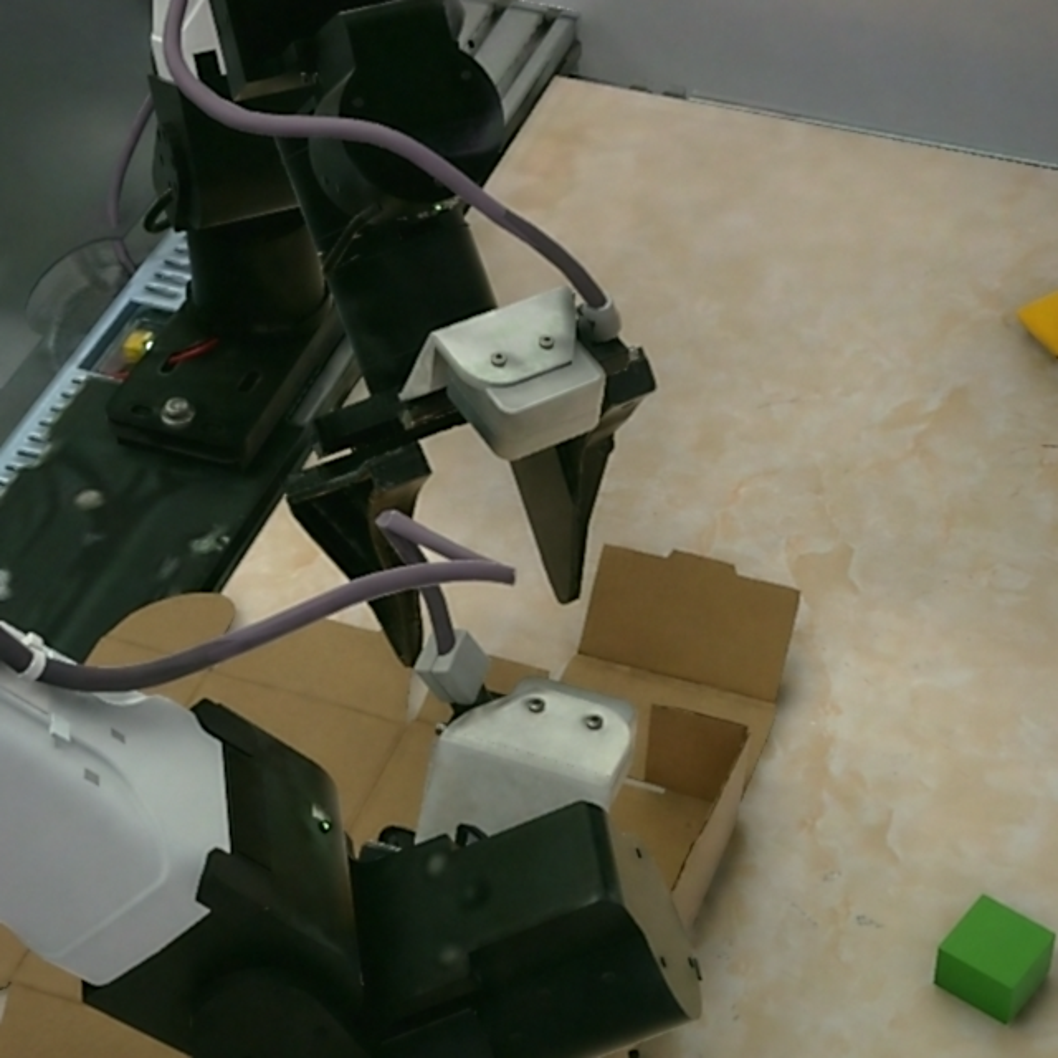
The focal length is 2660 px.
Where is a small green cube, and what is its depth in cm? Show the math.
Location: (1005, 974)
Opposite edges: (968, 1003), (1019, 912)
Apparent size = √((1019 - 968)² + (1003 - 912)²) = 104 px
Physical size ≈ 3.8 cm
Distance = focal length · physical size / apparent size = 2660 · 3.8 / 104 = 97.2 cm
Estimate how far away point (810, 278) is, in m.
1.297
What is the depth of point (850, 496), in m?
1.182
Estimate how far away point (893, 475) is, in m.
1.192
